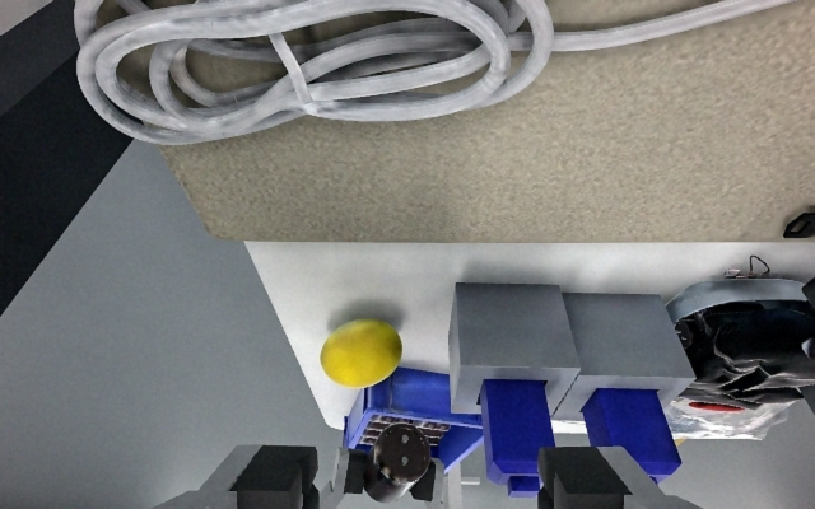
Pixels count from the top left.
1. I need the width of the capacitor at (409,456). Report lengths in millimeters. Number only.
26
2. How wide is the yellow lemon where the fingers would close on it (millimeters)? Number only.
76
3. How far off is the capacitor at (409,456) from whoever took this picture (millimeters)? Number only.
210
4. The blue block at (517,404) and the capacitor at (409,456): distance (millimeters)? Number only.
150
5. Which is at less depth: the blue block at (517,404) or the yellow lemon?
blue block
